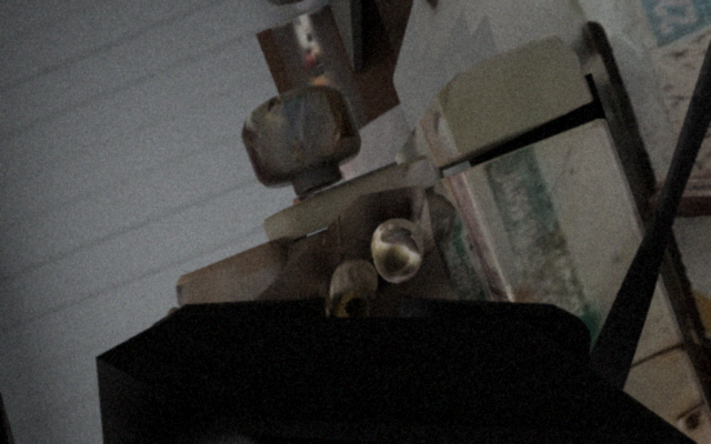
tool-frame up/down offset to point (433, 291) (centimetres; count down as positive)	1.2
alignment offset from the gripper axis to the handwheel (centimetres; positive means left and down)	4.7, -9.1
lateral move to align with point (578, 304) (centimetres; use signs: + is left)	-13.7
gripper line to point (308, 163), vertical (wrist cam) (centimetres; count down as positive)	-8.2
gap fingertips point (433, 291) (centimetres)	7.9
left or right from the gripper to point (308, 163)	left
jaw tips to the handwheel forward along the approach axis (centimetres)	5.4
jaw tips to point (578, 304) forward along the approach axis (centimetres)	2.9
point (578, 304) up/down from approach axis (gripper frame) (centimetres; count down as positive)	1.1
